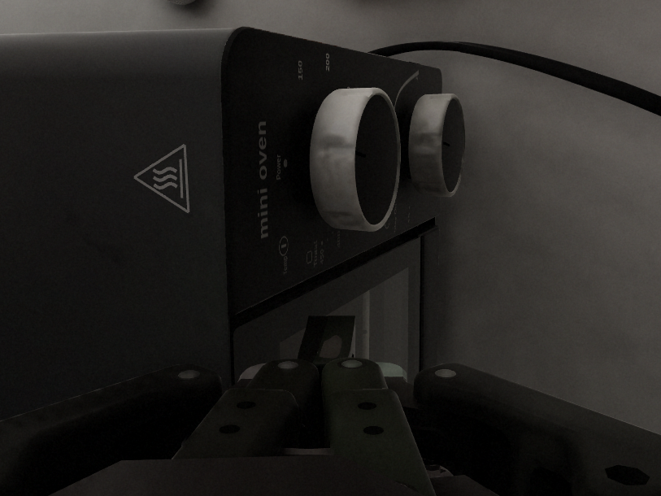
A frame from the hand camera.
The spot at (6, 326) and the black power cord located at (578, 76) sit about twenty-three centimetres from each other.
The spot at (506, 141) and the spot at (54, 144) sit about twenty-three centimetres from each other.
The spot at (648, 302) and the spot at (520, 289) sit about six centimetres from each other.
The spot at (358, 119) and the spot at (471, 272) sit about nineteen centimetres from each other.
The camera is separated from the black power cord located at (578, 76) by twenty-eight centimetres.
